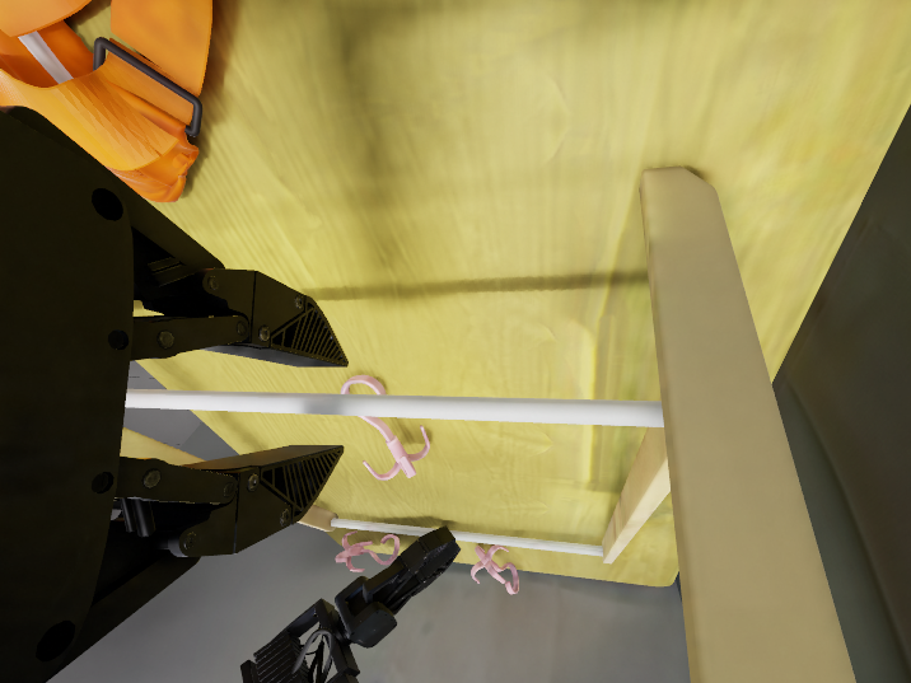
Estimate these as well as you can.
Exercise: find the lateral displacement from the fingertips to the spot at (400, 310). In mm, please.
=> 10 mm to the right
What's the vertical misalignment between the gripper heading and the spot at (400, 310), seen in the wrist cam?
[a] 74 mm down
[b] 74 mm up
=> b
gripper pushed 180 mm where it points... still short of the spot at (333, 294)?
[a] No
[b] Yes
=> a
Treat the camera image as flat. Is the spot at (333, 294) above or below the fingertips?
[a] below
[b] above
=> b
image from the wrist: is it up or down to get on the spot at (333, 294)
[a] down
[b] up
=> b
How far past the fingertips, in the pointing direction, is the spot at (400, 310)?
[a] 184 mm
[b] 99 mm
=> b
